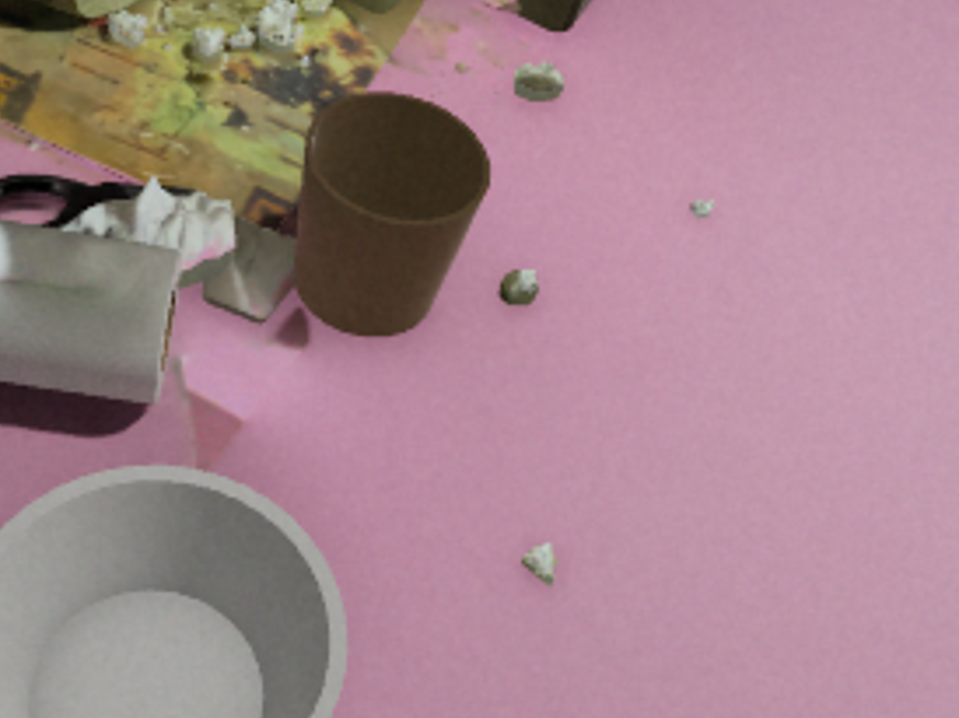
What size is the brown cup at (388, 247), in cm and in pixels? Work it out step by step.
Actual size ≈ 11.3 cm
Edge pixels: (379, 335), (404, 95)
Size in the image = √((404 − 379)² + (335 − 95)²) = 241 px
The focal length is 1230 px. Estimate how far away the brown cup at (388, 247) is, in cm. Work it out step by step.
Distance from the camera = focal length × actual size / size in the image = 1230 × 11.3 / 241 = 57.7 cm
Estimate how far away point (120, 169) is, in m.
0.623
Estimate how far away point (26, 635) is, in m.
0.450
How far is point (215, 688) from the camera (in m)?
0.468
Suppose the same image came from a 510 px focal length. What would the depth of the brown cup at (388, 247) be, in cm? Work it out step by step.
Distance from the camera = focal length × actual size / size in the image = 510 × 11.3 / 241 = 23.9 cm
